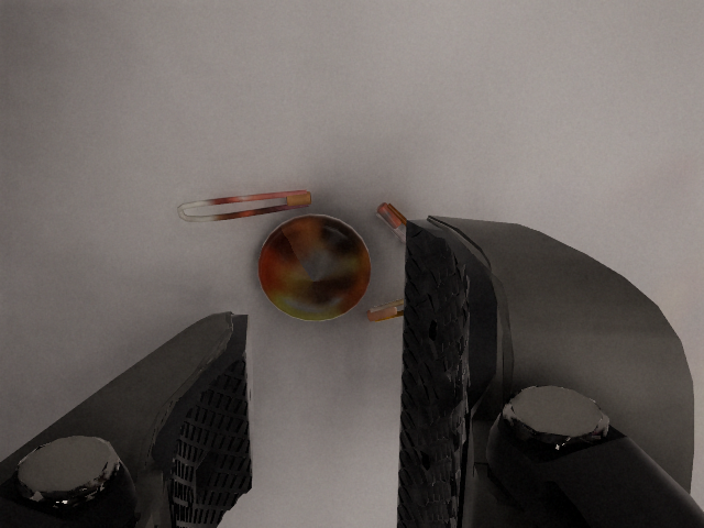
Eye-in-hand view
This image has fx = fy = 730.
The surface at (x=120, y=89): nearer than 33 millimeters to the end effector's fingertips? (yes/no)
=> no
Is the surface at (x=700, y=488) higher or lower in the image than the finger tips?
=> In the image, the surface at (x=700, y=488) appears lower than the finger tips.
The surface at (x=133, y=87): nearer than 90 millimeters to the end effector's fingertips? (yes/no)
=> yes
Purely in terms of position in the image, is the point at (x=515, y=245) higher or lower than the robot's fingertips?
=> In the image, the point at (x=515, y=245) appears higher than the robot's fingertips.
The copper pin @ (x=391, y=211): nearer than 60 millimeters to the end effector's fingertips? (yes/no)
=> yes
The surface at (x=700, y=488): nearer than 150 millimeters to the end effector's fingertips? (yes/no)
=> yes
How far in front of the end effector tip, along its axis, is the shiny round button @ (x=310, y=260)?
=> I'd say 1.2 centimeters.
